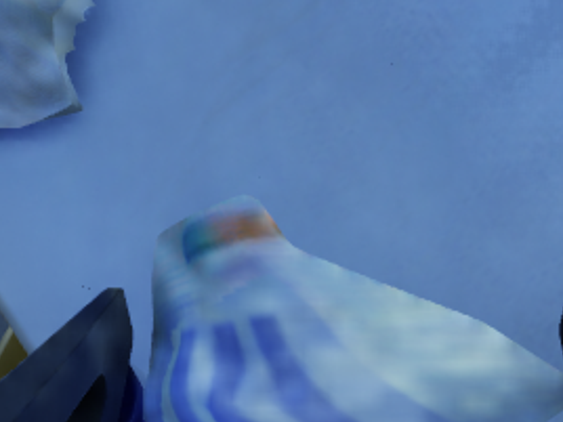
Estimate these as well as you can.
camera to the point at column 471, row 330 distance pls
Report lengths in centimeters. approx. 10.7cm
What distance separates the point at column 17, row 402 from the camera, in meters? approx. 0.096m
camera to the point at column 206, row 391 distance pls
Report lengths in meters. approx. 0.105m
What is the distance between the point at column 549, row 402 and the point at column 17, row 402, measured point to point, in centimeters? approx. 8.0cm
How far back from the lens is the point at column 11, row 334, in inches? approx. 27.9in
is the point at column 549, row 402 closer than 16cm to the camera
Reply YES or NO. YES
